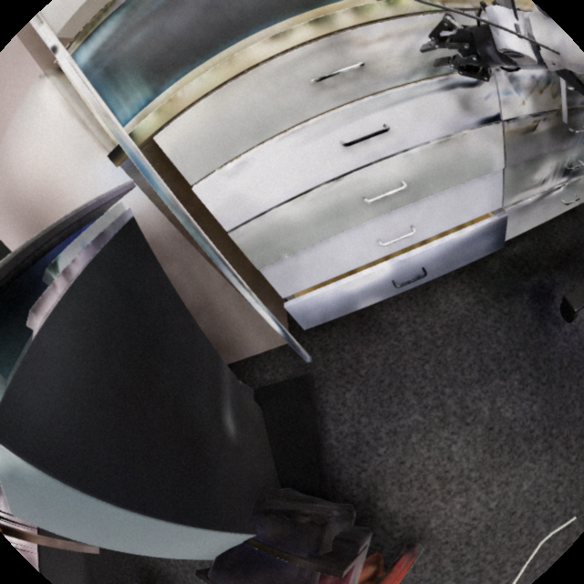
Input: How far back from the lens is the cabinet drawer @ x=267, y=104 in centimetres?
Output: 40.5 cm
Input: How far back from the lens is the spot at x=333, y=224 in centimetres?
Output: 61.1 cm
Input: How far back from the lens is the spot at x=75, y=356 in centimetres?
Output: 18.8 cm
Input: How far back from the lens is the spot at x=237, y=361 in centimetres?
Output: 108.8 cm
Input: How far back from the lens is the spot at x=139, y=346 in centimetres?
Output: 30.7 cm
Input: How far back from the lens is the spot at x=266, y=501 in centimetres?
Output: 46.5 cm
